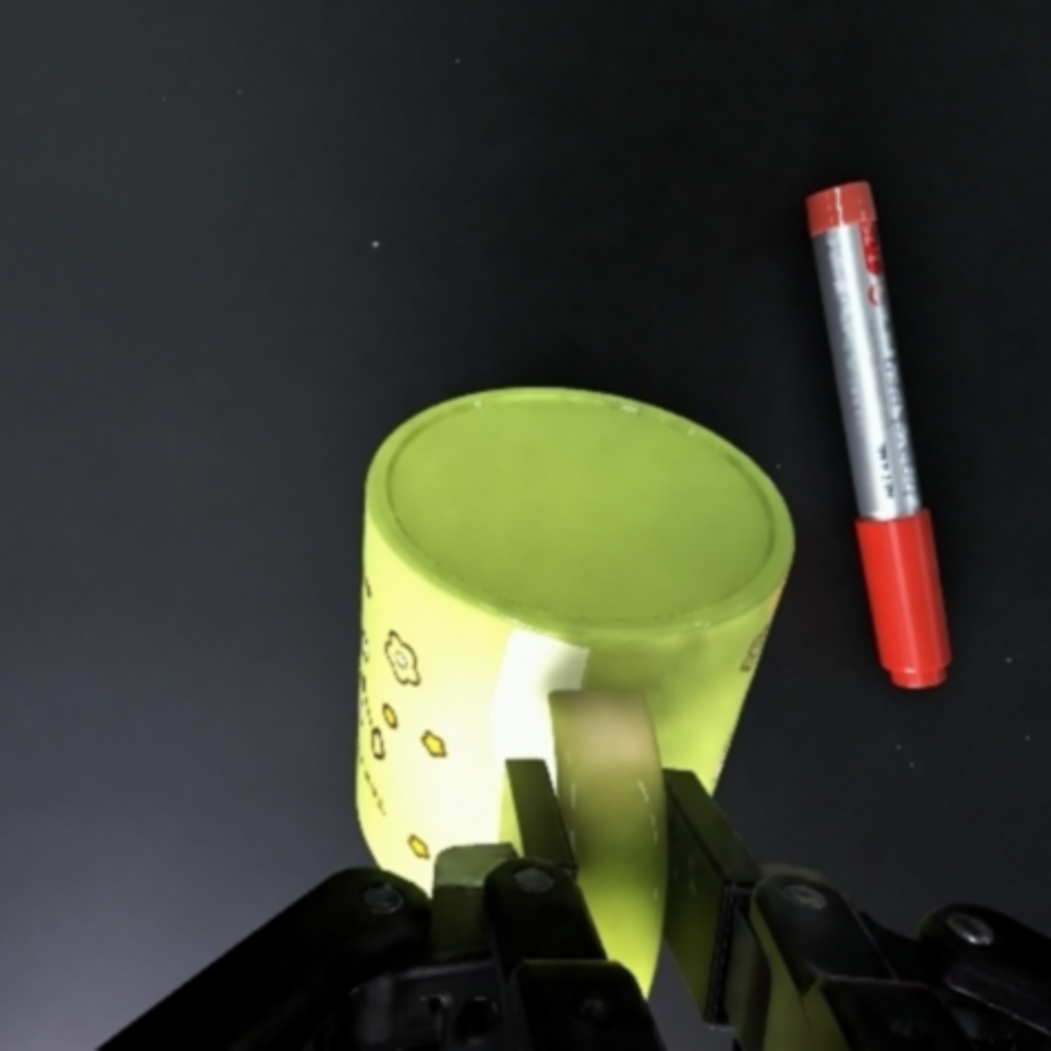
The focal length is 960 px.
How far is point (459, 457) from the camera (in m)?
0.20
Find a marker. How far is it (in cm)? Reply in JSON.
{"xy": [889, 497], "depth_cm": 26.1}
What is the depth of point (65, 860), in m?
0.28
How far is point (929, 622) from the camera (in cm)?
26.3
